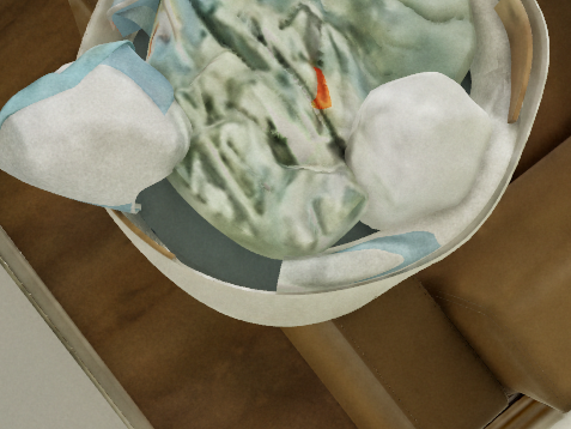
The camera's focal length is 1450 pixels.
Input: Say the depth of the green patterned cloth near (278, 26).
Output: 1.3m
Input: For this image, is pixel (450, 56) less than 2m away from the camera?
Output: Yes
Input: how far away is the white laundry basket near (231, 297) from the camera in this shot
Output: 1.3m
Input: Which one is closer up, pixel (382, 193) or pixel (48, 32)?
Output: Pixel (382, 193)
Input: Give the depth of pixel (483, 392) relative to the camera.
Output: 1.6m
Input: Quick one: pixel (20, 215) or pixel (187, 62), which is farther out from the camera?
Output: Pixel (20, 215)
